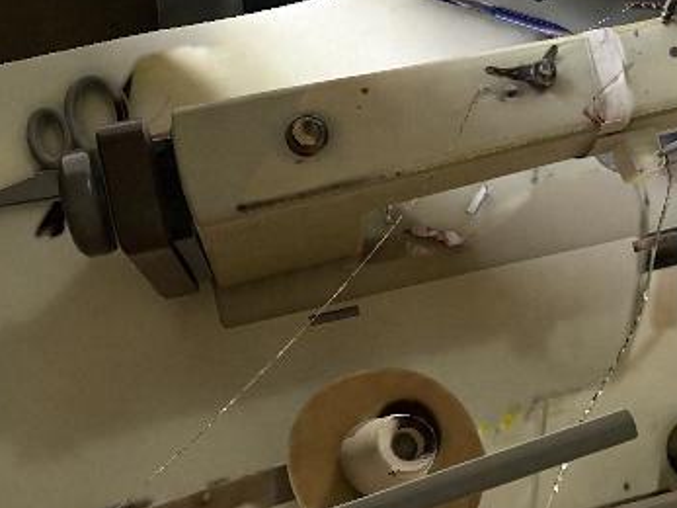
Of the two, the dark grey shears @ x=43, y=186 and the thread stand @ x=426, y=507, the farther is the dark grey shears.
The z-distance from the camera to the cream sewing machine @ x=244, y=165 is 69 cm.
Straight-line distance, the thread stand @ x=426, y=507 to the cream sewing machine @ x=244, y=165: 48 cm.
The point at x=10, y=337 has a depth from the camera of 87 cm.
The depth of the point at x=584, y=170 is 93 cm.
